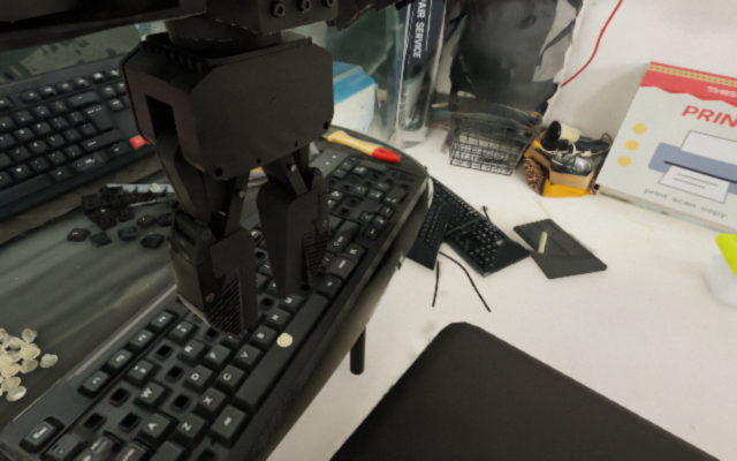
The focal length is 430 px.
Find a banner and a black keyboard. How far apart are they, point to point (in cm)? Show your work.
Banner: at (415, 65), depth ≈ 122.6 cm
Black keyboard: at (464, 233), depth ≈ 113.8 cm
Offset in the image plane ≈ 49.6 cm
Depth offset = 122.6 - 113.8 = 8.8 cm
Distance = sqrt(offset in the image plane^2 + depth offset^2) = sqrt(49.6^2 + 8.8^2) = 50.4 cm
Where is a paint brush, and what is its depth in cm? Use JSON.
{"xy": [375, 150], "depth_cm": 58.4}
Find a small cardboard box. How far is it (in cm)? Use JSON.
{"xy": [565, 161], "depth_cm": 136.3}
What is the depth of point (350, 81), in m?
1.15
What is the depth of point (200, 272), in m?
0.22
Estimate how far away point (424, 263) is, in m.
1.03
